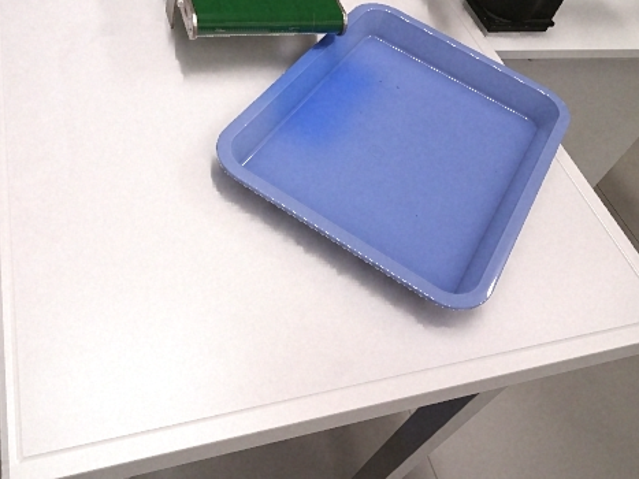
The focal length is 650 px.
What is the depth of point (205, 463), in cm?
112.1
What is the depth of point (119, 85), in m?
0.603
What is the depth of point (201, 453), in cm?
42.6
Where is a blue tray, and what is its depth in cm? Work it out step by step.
Position in the image: (372, 140)
Endpoints: (275, 82), (527, 215)
Size in pixels = sqrt((527 - 275)^2 + (215 - 82)^2) = 285 px
Real size: about 25.2 cm
Distance from the camera = focal length * real size / size in pixels = 650 * 25.2 / 285 = 57.5 cm
